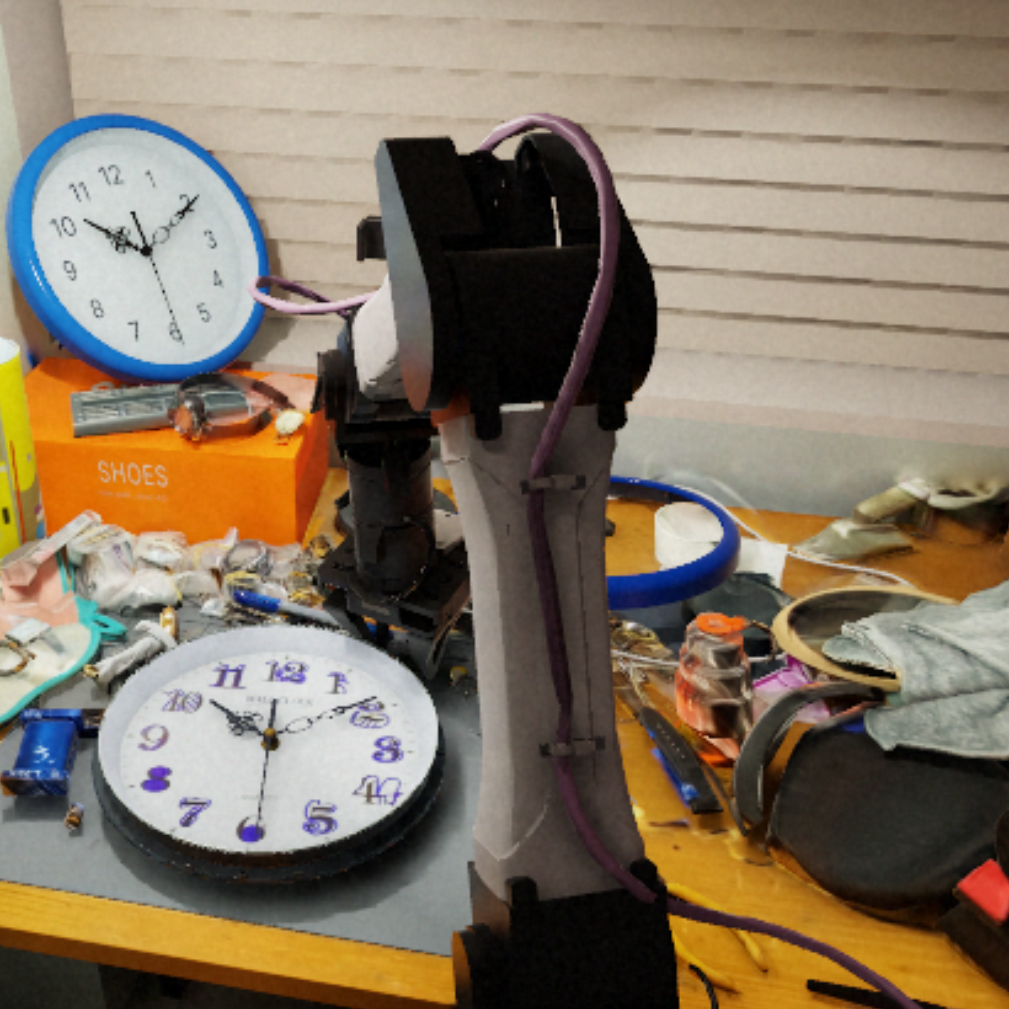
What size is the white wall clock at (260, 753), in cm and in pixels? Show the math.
True span ≈ 23.1 cm
Opposite edges: (93, 753), (445, 753)
Span in the image = 445 - 93 = 352 px
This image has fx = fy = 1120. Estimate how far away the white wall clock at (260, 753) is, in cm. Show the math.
Distance from the camera = focal length × true span / span in the image = 1120 × 23.1 / 352 = 73.5 cm
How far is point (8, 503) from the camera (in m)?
0.92
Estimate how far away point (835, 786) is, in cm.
71.7
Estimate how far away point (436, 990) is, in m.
0.64
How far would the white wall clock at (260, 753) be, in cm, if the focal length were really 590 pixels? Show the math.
Distance from the camera = focal length × true span / span in the image = 590 × 23.1 / 352 = 38.7 cm
